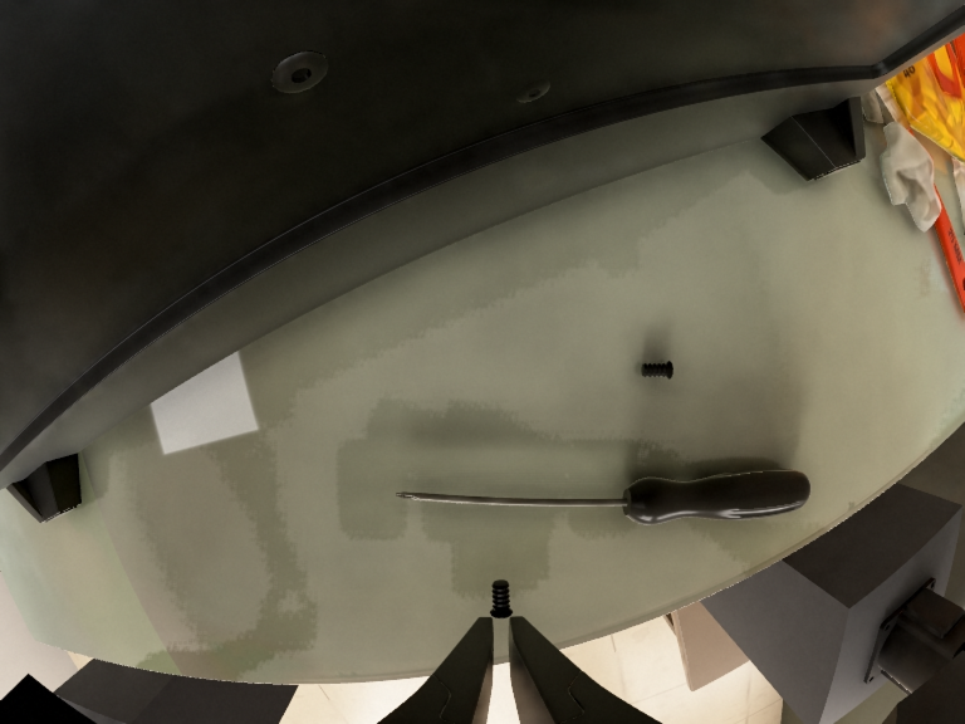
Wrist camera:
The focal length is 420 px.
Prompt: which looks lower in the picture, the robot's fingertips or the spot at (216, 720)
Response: The spot at (216, 720) is lower in the picture.

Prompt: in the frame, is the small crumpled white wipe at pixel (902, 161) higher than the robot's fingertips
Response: Yes.

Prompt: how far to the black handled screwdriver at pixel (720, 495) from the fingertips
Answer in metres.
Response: Something like 0.081m.

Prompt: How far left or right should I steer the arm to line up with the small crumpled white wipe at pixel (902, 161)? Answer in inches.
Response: Should be 7.7in to the right.

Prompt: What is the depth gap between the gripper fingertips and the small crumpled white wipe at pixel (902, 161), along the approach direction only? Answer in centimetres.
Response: 3.4cm along the approach axis.

